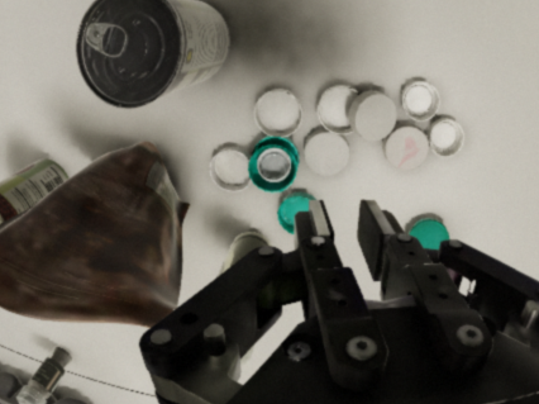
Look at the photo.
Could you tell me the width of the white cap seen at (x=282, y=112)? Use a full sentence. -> To fit around the white cap seen at (x=282, y=112), the fingers should spread 4.0 centimetres.
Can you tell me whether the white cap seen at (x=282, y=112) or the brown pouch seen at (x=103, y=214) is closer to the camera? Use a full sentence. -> Of the white cap seen at (x=282, y=112) and the brown pouch seen at (x=103, y=214), the shallower in depth is the brown pouch.
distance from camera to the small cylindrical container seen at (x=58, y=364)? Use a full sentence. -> The small cylindrical container seen at (x=58, y=364) appears at a camera distance of 47.8 centimetres.
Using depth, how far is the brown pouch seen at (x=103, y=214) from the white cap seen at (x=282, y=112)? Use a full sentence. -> Going straight from the brown pouch seen at (x=103, y=214) to the white cap seen at (x=282, y=112) covers 16.8 centimetres.
